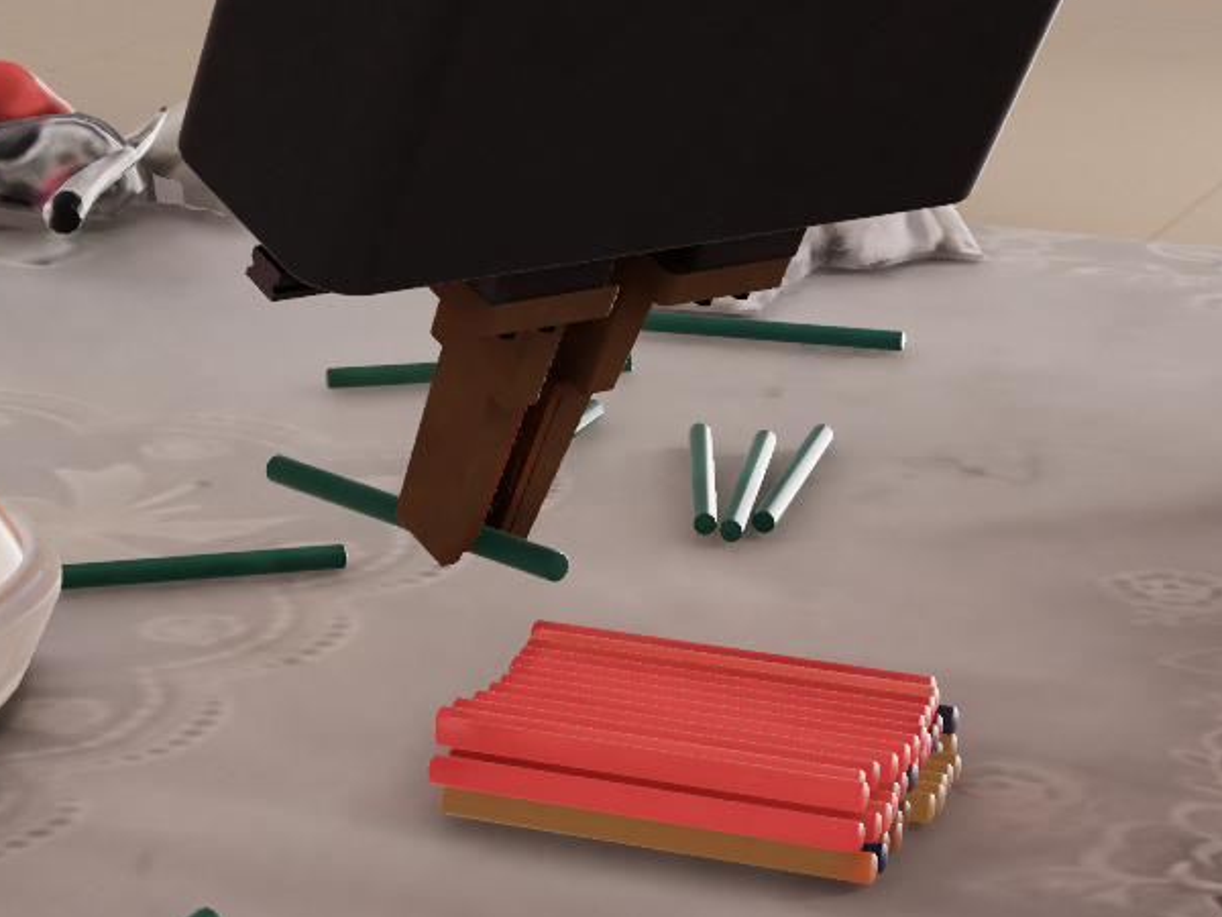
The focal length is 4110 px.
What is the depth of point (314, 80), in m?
0.575
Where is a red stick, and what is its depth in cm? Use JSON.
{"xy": [508, 781], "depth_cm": 67.7}
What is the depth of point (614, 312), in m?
0.648
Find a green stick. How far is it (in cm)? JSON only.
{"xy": [314, 559], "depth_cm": 81.9}
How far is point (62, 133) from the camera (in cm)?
113.1
